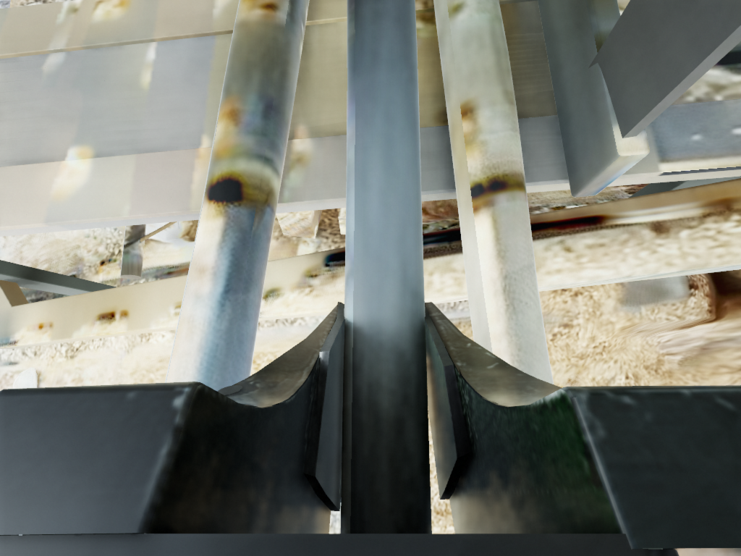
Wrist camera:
By how much should the gripper move forward to bring its tips level with the long scorched rod at (510, 281)? [inches]
1.1
From the wrist camera, does the long scorched rod at (510, 281) show up left or right of the gripper?
right
How much further along its pointing direction must the tool tip go to reach the level of the scorched blue-grey rod at (234, 266)? [inches]
1.0
Check whether the end effector's approach axis comes within 1.1 in of the scorched blue-grey rod at (234, 266). Write 1 for yes and 0 for no.
0
